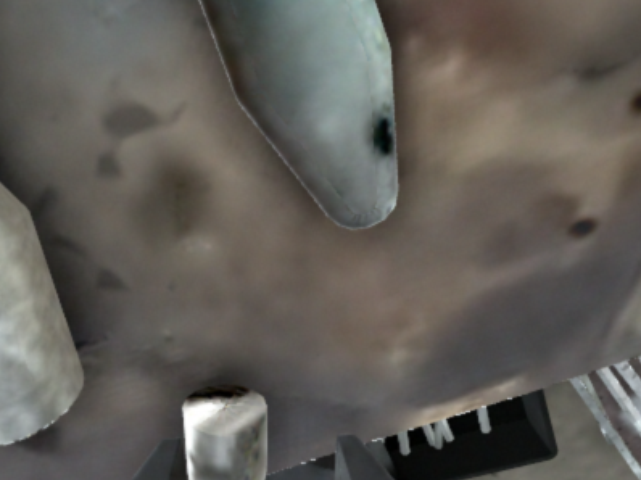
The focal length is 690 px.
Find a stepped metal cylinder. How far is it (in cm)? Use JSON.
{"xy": [215, 458], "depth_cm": 11.0}
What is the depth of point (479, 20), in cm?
9.2
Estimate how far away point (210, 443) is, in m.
0.109
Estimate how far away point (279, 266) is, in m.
0.109
